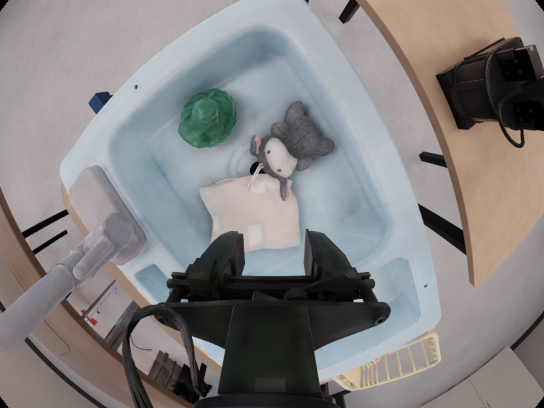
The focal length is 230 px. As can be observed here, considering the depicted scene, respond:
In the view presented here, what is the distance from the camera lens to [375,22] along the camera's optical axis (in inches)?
8.68

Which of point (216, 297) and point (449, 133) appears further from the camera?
point (449, 133)

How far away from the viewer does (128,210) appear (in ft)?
0.537

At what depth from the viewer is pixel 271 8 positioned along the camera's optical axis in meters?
0.121

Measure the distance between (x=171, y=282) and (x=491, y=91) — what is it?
324 mm

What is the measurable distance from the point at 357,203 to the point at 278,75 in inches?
5.73

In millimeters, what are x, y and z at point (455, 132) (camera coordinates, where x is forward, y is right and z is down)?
(249, 269, -105)

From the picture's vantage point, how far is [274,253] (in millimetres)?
239

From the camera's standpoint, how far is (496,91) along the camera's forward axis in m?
0.139

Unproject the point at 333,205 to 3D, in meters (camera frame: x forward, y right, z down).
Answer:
(0.222, 0.061, 0.001)

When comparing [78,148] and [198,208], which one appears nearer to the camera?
[78,148]

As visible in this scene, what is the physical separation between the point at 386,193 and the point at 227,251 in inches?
4.91

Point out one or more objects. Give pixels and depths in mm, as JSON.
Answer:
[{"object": "dish rack", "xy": [352, 376], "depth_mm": 309}, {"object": "green broccoli", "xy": [216, 120], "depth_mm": 164}, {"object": "beige cloth pouch", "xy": [261, 213], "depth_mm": 203}, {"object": "grey toy faucet", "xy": [66, 277], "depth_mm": 101}, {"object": "grey plush mouse", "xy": [270, 151], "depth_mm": 178}]

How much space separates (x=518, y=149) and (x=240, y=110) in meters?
0.505

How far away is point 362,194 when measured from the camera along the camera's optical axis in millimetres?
217

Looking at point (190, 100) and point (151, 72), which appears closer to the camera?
point (151, 72)

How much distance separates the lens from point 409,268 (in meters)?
0.186

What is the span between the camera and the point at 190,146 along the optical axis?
0.206m
